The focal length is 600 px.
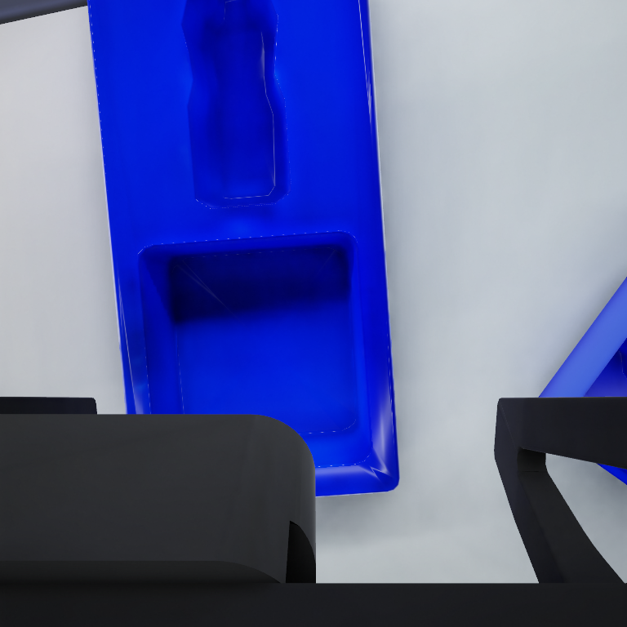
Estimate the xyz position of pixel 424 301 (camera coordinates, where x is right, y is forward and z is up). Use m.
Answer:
(0.037, 0.201, 0.004)

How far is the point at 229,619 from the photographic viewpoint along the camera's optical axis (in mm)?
32

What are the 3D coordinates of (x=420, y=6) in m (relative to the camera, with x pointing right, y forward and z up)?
(0.034, 0.195, 0.099)

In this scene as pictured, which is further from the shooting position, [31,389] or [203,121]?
[31,389]

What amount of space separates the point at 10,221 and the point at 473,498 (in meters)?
0.181

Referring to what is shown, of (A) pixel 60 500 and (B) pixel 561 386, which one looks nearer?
(A) pixel 60 500

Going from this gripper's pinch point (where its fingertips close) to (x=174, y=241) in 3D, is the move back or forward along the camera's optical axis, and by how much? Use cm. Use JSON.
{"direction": "forward", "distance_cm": 3.3}

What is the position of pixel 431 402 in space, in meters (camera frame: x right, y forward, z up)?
(0.040, 0.203, -0.030)

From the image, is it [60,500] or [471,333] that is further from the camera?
[471,333]

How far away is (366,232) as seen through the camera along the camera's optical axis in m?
0.168

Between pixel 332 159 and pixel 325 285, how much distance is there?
0.045 m

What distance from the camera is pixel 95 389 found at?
0.204 m

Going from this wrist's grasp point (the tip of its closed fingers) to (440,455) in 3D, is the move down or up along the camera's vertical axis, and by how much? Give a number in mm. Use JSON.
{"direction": "down", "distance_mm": 23}

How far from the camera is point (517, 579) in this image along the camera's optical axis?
20.7cm

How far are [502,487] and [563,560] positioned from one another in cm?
10.4

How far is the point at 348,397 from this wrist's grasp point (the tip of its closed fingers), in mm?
65

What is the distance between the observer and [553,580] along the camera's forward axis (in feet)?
0.345

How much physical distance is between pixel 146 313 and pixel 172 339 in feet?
0.081

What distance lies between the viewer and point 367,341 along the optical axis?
170 mm

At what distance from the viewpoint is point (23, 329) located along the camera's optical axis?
0.203 metres

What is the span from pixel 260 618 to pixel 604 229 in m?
0.199

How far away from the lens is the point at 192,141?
169 millimetres

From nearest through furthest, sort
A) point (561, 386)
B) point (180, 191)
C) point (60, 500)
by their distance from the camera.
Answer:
point (60, 500), point (180, 191), point (561, 386)

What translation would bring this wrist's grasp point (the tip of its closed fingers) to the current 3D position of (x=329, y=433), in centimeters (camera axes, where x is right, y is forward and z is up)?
(0.9, 6.3, -1.4)

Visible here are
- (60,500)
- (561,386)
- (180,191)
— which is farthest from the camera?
(561,386)

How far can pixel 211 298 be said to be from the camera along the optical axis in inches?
7.78
